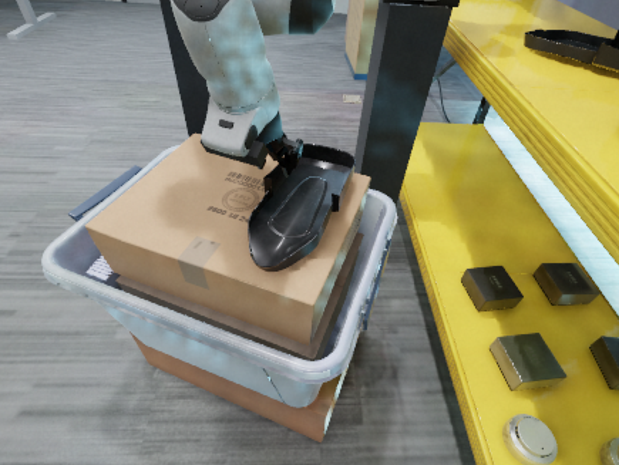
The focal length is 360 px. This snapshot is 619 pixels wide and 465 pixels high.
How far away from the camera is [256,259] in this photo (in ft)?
1.895

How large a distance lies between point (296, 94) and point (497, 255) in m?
1.780

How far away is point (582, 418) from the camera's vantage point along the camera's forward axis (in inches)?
30.08

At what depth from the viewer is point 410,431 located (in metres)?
0.936

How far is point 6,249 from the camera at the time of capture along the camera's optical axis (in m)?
1.332

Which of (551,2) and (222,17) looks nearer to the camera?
(222,17)

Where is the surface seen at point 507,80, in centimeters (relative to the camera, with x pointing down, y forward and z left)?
(-29.4, 70.5, -38.4)

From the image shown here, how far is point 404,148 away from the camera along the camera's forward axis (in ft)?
3.448

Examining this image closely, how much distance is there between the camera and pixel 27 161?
1.739 meters

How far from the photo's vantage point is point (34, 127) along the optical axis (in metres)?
1.968

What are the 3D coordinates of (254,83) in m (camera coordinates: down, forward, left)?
(-0.181, 0.445, 0.067)

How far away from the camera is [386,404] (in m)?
0.984

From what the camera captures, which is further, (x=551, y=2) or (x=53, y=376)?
(x=551, y=2)

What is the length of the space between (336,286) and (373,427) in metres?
0.486

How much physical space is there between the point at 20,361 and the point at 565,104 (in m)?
1.469

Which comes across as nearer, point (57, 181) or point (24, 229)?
point (24, 229)

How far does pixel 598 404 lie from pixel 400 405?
0.453m
